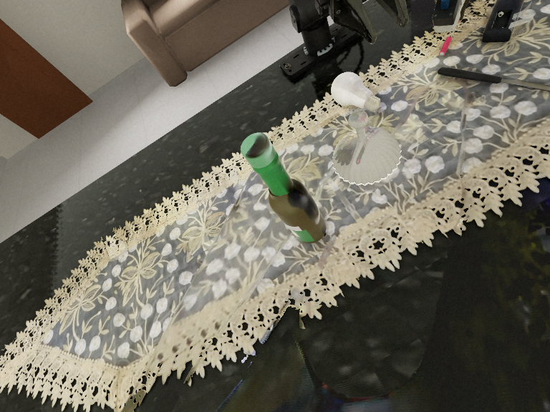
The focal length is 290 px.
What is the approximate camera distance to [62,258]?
0.687 meters

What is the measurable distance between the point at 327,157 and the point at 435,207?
0.199 metres

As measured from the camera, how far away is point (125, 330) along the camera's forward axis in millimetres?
516

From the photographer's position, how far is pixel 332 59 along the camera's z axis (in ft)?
2.206

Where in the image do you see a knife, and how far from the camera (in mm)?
(523, 83), 458 mm

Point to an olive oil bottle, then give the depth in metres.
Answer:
(291, 202), 0.359 metres

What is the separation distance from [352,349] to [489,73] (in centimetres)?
50.2

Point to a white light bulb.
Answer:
[360, 96]

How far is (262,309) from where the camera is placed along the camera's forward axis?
441 mm

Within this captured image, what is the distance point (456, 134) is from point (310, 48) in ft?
1.268

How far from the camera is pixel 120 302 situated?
21.74 inches

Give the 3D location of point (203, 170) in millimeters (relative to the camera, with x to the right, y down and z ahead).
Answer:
(-161, -79, 653)

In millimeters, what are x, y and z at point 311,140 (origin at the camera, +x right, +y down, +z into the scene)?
(72, -128, 571)

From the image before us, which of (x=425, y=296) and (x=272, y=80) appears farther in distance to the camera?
(x=272, y=80)

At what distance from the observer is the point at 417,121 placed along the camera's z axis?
0.501 meters

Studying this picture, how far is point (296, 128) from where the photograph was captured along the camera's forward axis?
60.3cm

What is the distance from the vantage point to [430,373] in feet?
1.093

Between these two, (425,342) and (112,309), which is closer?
(425,342)

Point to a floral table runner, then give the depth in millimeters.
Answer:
[249,247], 504 millimeters

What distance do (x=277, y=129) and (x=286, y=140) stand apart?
1.70 inches

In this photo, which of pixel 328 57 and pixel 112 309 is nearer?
pixel 112 309
